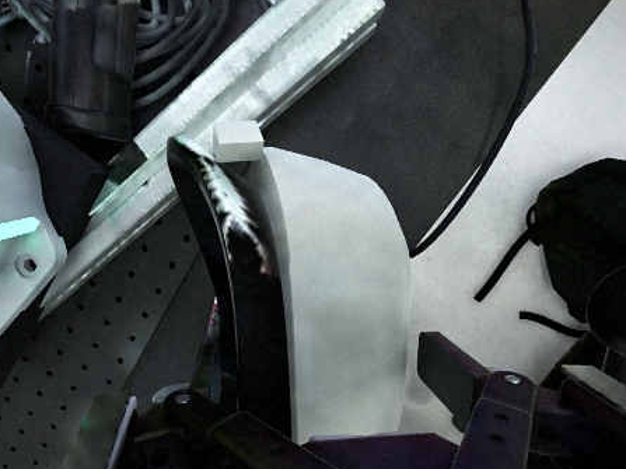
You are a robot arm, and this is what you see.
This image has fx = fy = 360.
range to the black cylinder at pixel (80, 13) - 20.3 cm
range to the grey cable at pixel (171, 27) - 22.6 cm
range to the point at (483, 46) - 26.7 cm
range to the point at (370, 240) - 13.6 cm
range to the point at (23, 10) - 21.5 cm
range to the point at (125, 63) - 21.6 cm
